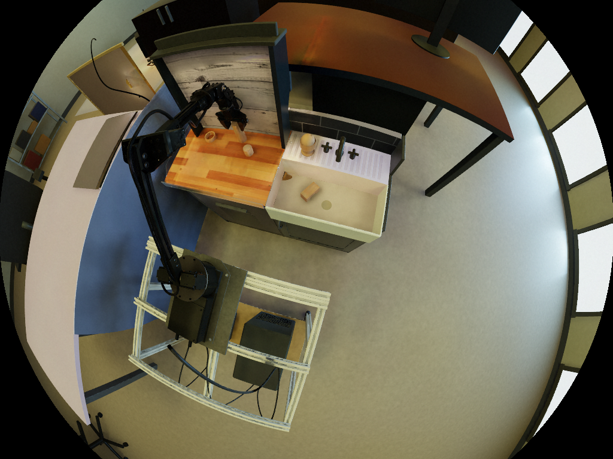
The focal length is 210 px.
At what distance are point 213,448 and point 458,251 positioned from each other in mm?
2126

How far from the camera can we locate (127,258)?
1.842 ft

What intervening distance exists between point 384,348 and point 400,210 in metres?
0.796

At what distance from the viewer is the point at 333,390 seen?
92.7 centimetres

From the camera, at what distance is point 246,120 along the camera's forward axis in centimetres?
52.5

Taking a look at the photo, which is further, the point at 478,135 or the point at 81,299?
the point at 478,135

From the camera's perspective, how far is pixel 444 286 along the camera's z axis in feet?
3.460

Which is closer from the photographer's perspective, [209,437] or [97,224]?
[97,224]

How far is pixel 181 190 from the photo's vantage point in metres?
0.837

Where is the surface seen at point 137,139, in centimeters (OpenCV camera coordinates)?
(-24.5, -13.1, 21.9)

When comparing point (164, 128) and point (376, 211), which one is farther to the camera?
point (376, 211)

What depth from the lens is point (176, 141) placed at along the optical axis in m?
0.248

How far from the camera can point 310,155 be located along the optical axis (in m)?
0.627

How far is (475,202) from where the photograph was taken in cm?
118.0

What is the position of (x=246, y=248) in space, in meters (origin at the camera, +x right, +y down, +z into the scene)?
(-0.323, 0.101, 1.105)

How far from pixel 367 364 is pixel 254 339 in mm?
725

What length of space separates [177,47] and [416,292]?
1.430m
